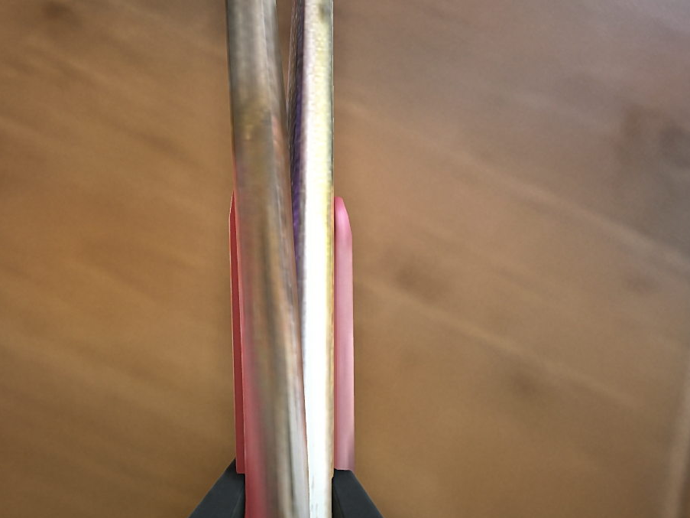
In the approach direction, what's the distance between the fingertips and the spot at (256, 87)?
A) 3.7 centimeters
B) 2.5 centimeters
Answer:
B
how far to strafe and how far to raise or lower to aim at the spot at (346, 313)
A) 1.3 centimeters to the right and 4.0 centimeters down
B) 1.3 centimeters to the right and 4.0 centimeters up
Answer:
B
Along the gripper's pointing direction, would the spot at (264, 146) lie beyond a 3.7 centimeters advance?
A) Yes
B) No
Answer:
B
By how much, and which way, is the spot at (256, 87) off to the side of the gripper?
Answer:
0.7 centimeters to the left.
